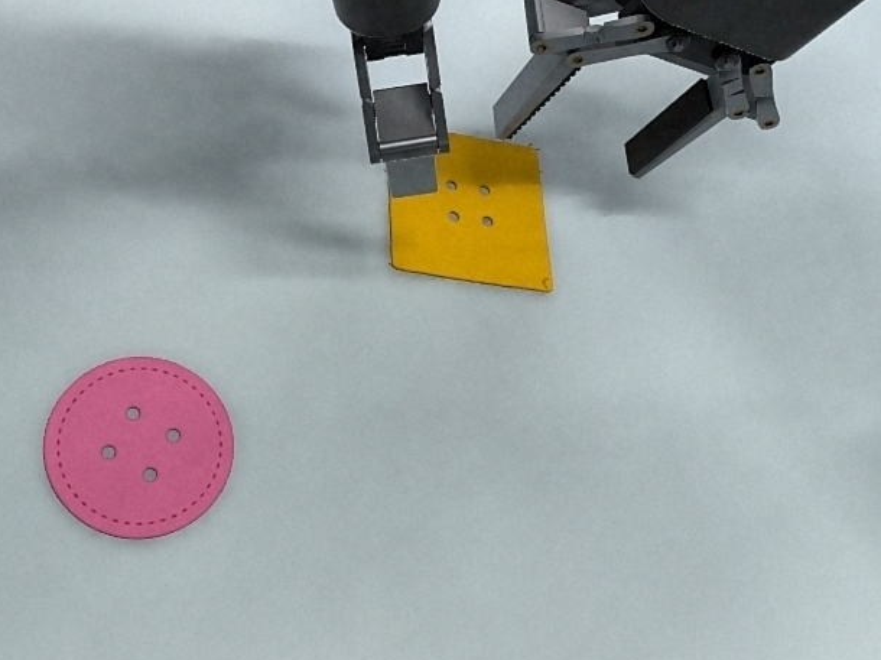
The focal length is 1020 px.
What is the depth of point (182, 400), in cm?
46.3
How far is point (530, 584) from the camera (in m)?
0.474
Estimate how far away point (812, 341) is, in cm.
60.4
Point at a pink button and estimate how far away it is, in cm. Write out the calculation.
Position in the image: (88, 413)
Endpoints: (43, 448), (233, 448)
Span in pixels = 233 - 43 = 190 px
True span ≈ 8.1 cm
Depth = focal length × true span / span in pixels = 1020 × 8.1 / 190 = 43.5 cm
